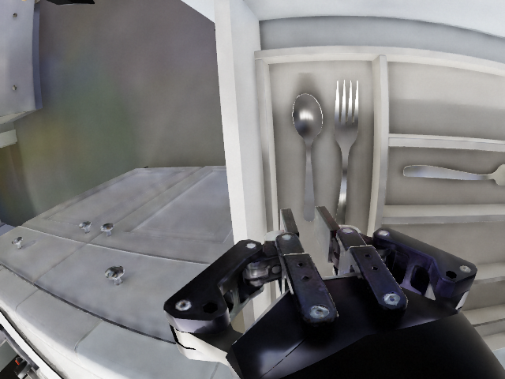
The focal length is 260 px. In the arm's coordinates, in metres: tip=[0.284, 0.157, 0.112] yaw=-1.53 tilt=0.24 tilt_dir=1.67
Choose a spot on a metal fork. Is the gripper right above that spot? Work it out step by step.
Metal fork: at (349, 135)
Where the gripper would land: (307, 180)
Gap right in the image: about 0.042 m
Gap up in the image: about 0.045 m
Image right, in the arm's axes = (cos(yaw), sin(yaw)) = (cos(-1.53), sin(-1.53)) = (0.041, -0.999)
Image up, in the arm's axes = (-sin(yaw), cos(yaw)) = (0.999, 0.041)
Move = gap right * image right + gap up * image up = 0.042 * (0.041, -0.999) + 0.045 * (0.999, 0.041) = (0.047, -0.040) m
Target = tip + move = (0.284, 0.157) + (0.047, -0.040) = (0.331, 0.117) m
Distance to move = sqrt(0.047^2 + (-0.040)^2) = 0.062 m
Lined up (within 0.02 m)? 0.062 >= 0.02, so no
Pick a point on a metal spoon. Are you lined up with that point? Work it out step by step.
Metal spoon: at (309, 111)
Where the gripper would land: (307, 180)
Gap right in the image: about 0.004 m
Gap up in the image: about 0.068 m
Image right, in the arm's axes = (cos(yaw), sin(yaw)) = (cos(-1.53), sin(-1.53)) = (0.041, -0.999)
Image up, in the arm's axes = (-sin(yaw), cos(yaw)) = (0.999, 0.041)
Move = gap right * image right + gap up * image up = 0.004 * (0.041, -0.999) + 0.068 * (0.999, 0.041) = (0.068, -0.001) m
Target = tip + move = (0.284, 0.157) + (0.068, -0.001) = (0.352, 0.156) m
Distance to move = sqrt(0.068^2 + (-0.001)^2) = 0.068 m
Lined up (within 0.02 m)? 0.068 >= 0.02, so no
